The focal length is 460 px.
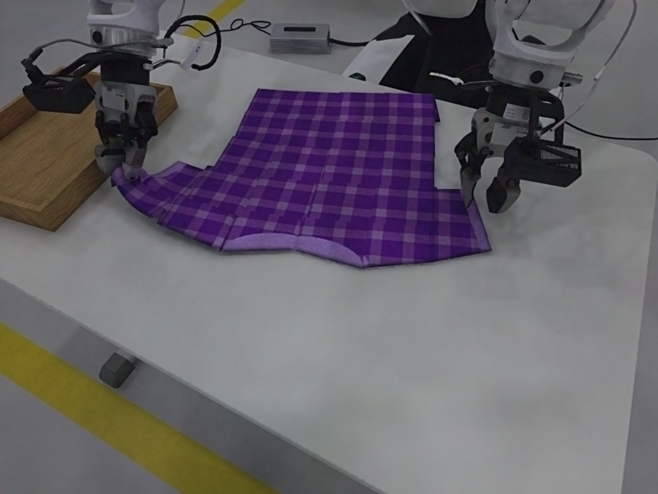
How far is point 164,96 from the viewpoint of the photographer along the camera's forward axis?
2.448 feet

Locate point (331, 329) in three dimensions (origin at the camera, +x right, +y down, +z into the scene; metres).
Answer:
(0.002, 0.089, 0.501)

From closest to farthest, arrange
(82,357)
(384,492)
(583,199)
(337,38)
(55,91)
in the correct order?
(384,492) → (55,91) → (583,199) → (82,357) → (337,38)

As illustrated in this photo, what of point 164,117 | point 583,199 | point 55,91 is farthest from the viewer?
point 164,117

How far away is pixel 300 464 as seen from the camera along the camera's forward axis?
102.1 cm

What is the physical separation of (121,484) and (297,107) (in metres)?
0.889

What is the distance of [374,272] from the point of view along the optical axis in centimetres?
54.9

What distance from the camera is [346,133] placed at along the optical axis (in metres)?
0.715

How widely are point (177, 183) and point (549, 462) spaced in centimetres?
54.9

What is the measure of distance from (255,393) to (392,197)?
313 mm

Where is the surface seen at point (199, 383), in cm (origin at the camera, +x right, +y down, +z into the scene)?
(-13.1, 13.7, 46.5)

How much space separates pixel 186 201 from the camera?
0.616 metres

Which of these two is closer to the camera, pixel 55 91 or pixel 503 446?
pixel 503 446

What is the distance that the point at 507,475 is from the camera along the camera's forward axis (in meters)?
0.402

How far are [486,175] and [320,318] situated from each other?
329 millimetres

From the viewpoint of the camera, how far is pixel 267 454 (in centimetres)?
103.6

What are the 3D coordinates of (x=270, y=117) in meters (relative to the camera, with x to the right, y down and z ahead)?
(-0.094, -0.210, 0.744)

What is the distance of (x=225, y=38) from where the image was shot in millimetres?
2136

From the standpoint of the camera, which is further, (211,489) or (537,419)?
(211,489)

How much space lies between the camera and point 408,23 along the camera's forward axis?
143.1 centimetres

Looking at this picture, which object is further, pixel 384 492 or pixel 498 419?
pixel 498 419

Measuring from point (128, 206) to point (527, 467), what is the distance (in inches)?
22.16

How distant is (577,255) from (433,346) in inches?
8.90
